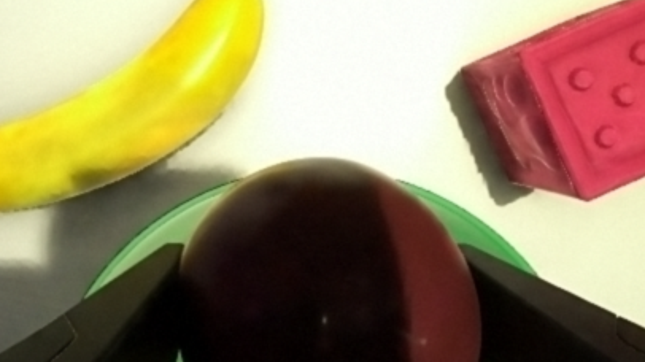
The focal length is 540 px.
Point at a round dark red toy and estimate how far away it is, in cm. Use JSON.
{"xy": [280, 304], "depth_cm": 7.6}
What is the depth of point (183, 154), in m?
0.230
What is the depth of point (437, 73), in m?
0.227
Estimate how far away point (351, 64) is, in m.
0.228
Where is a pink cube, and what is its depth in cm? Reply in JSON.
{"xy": [601, 137], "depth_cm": 17.5}
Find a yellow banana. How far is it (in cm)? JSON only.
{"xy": [129, 127], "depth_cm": 19.5}
